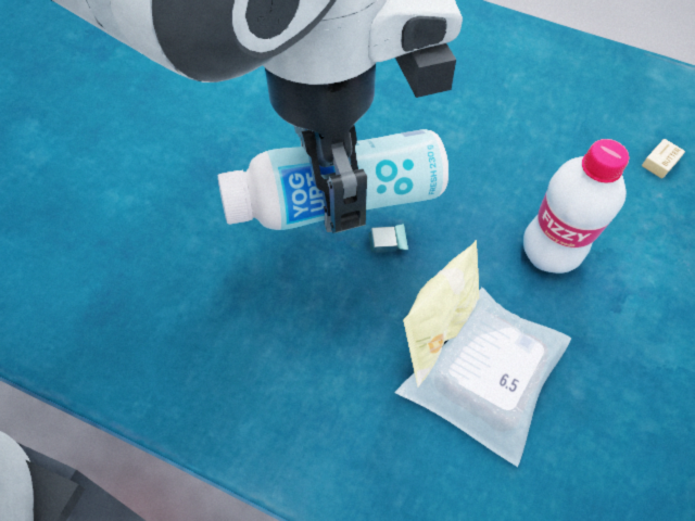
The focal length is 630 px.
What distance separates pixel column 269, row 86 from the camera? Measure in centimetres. 42.1 centimetres
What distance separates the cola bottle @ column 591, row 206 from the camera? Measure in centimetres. 51.5 centimetres
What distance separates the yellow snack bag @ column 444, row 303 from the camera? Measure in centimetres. 49.1 centimetres
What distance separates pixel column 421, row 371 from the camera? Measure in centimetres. 50.6 centimetres
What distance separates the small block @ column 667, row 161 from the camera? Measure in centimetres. 67.6 centimetres
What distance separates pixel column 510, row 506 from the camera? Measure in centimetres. 49.9 centimetres
